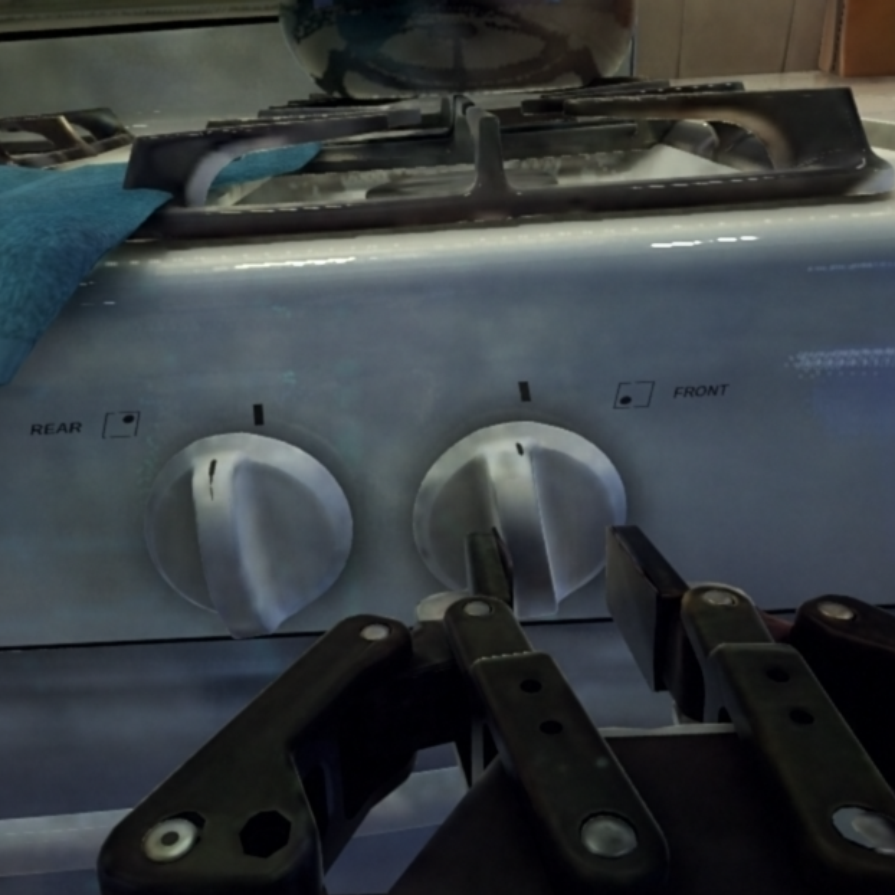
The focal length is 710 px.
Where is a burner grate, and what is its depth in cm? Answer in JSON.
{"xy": [756, 143], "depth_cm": 30.2}
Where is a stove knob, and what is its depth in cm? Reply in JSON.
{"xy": [261, 514], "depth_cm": 18.8}
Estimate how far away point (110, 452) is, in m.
0.204
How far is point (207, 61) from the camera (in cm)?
65.2
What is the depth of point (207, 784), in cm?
8.6
